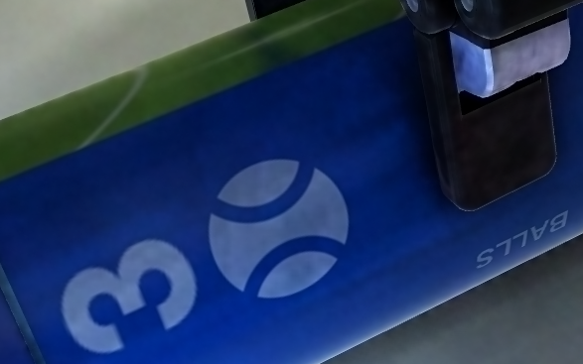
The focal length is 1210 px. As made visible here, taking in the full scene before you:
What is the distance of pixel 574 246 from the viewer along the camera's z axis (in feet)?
0.900

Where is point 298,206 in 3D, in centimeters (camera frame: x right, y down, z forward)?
(0.1, 0.4, 21.6)

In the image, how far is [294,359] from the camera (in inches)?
9.04

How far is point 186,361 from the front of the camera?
21.4cm

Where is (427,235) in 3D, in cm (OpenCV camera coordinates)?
(2.6, 1.0, 22.6)

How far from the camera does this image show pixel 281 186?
0.215 m

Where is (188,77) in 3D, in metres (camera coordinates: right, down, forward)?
(-0.019, -0.019, 0.226)

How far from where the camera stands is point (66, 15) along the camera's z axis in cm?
44.2

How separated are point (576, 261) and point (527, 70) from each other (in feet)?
0.290

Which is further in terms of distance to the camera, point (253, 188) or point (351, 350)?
point (351, 350)

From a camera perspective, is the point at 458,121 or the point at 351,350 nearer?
the point at 458,121

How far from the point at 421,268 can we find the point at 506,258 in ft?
0.075

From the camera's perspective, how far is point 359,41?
0.751 feet

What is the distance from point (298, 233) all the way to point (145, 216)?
0.090 feet

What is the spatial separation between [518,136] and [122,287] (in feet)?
0.244

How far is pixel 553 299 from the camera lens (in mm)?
261

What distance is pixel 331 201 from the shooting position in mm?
218

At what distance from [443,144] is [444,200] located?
0.018m

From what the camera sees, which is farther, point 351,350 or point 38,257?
point 351,350

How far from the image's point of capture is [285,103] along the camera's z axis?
0.724ft

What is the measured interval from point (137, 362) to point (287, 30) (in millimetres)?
70
